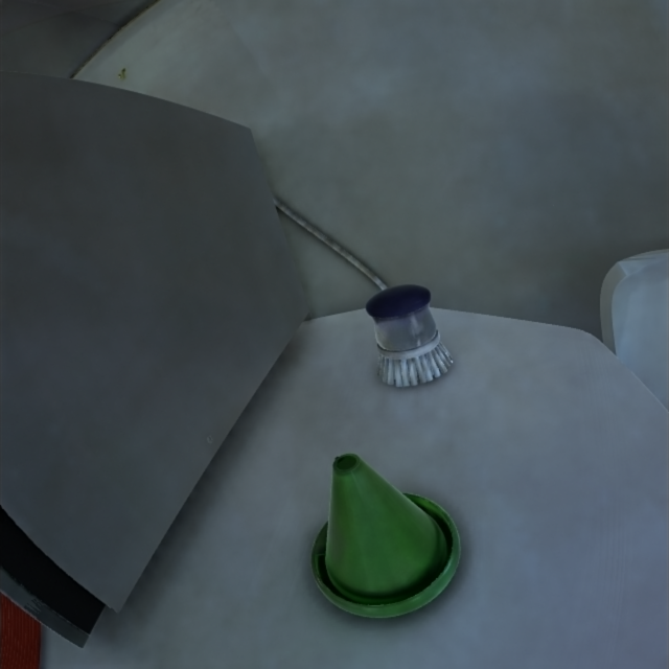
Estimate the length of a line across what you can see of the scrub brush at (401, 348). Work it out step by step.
True size ≈ 5.4 cm
Endpoints: (379, 354), (440, 339)
Apparent size = √((440 − 379)² + (354 − 339)²) = 63 px
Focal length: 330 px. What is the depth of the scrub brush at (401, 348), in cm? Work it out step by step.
Depth = focal length × true size / apparent size = 330 × 5.4 / 63 = 28.3 cm
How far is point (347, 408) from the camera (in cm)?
27.2
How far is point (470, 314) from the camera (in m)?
0.372
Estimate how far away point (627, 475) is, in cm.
11.7
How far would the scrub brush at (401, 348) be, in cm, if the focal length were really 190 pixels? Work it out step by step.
Depth = focal length × true size / apparent size = 190 × 5.4 / 63 = 16.3 cm
